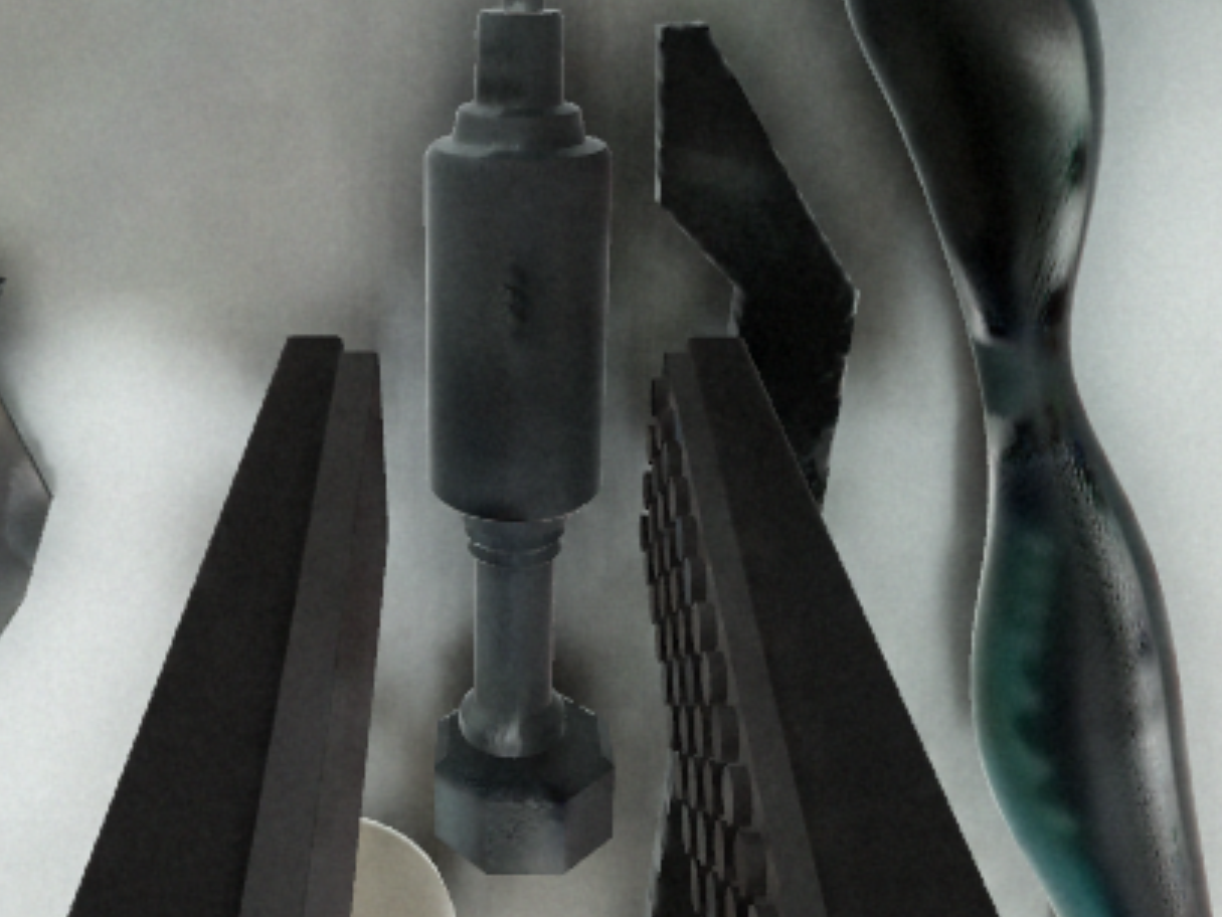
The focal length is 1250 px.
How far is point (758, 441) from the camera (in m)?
0.089
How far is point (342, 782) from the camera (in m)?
0.075
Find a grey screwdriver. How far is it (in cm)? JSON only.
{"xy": [538, 266], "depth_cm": 9.8}
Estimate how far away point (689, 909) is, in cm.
12.9
